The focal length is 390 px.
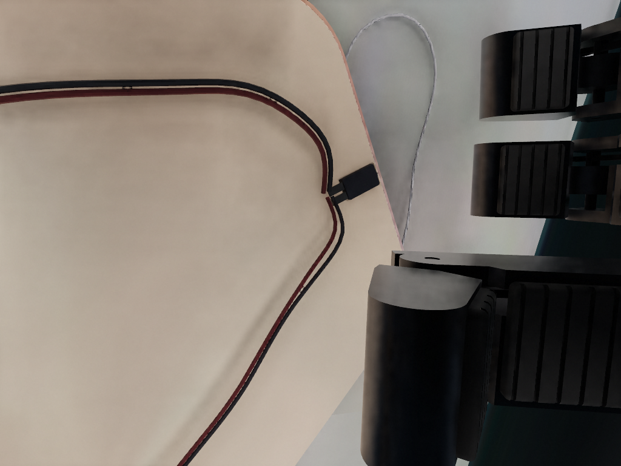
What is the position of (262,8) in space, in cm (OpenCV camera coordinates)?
(-1.5, -7.0, 12.3)

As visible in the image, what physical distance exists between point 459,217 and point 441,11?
0.330ft

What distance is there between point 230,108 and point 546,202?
10.1 cm

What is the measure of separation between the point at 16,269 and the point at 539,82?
0.522 ft

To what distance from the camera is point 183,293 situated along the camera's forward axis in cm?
13.8

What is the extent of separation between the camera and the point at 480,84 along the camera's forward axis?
11.7cm

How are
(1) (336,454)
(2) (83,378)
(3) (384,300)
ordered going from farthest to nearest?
1. (1) (336,454)
2. (2) (83,378)
3. (3) (384,300)

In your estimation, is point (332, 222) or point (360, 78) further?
point (360, 78)

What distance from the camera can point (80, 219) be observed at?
12.0 cm

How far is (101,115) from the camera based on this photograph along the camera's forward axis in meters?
0.115

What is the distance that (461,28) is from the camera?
0.586 feet

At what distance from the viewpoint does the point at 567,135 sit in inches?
8.53

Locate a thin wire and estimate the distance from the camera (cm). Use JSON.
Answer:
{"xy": [433, 91], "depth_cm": 18.3}

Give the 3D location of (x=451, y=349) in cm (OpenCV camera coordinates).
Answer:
(1.7, 1.4, 4.7)

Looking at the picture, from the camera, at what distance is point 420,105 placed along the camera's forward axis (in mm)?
185

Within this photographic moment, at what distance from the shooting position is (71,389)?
0.435ft

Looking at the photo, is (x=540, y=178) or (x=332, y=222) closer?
(x=540, y=178)
